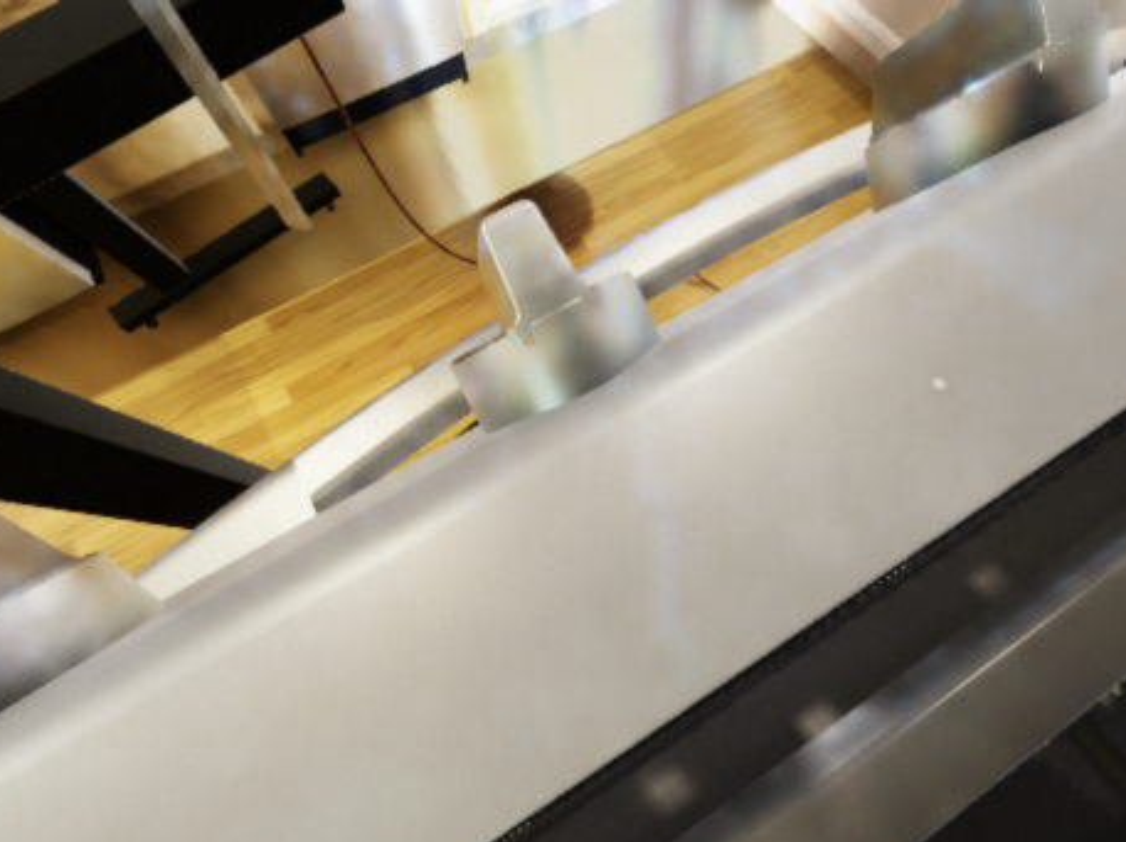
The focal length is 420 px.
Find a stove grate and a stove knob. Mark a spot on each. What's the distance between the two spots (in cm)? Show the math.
Stove grate: pixel (1090, 611), depth ≈ 5.6 cm
Stove knob: pixel (506, 372), depth ≈ 7.7 cm
Gap in the image plane ≈ 8.9 cm
Depth gap = 7.7 - 5.6 = 2.1 cm
Total distance = sqrt(gap in the image plane^2 + depth gap^2) = sqrt(8.9^2 + 2.1^2) = 9.1 cm
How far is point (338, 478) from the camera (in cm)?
16.6
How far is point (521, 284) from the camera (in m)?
0.072
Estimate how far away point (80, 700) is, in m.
0.063
